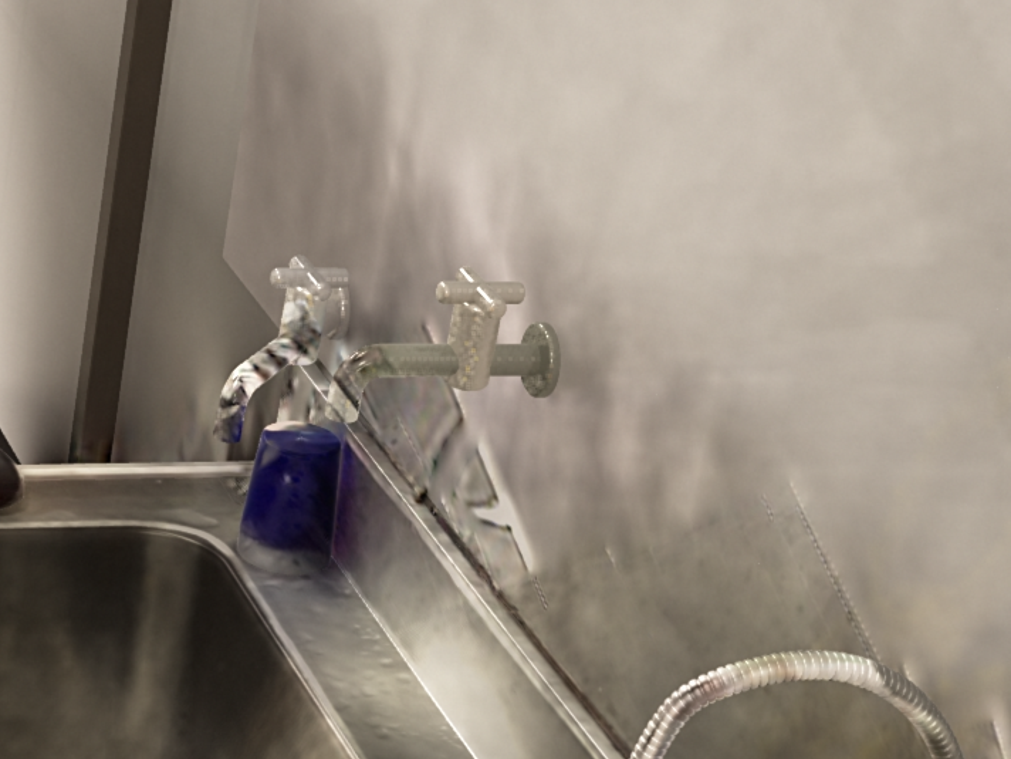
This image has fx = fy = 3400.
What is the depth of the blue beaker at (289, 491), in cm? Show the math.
Physical size ≈ 12.3 cm
Edge pixels: (282, 574), (296, 422)
Apparent size = √((296 - 282)² + (574 - 422)²) = 153 px
Depth = focal length · physical size / apparent size = 3400 · 12.3 / 153 = 273.3 cm
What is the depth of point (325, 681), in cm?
257.7
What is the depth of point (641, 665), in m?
2.287
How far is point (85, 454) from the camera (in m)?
3.359
